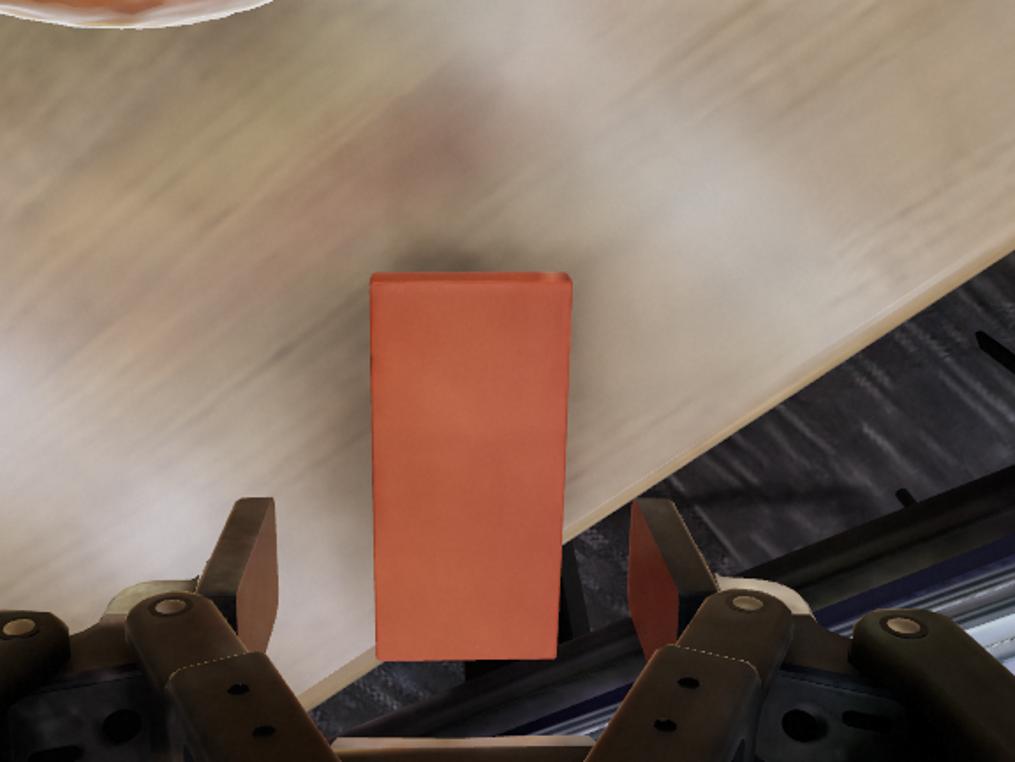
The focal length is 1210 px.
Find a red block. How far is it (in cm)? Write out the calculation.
Position in the image: (437, 424)
Endpoints: (372, 466), (565, 466)
Size in the image = 565 - 372 = 193 px
True size ≈ 3.6 cm
Distance from the camera = focal length · true size / size in the image = 1210 · 3.6 / 193 = 22.6 cm
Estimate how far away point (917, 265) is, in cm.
25.1
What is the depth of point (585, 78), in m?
0.237
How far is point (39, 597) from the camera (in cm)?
28.1
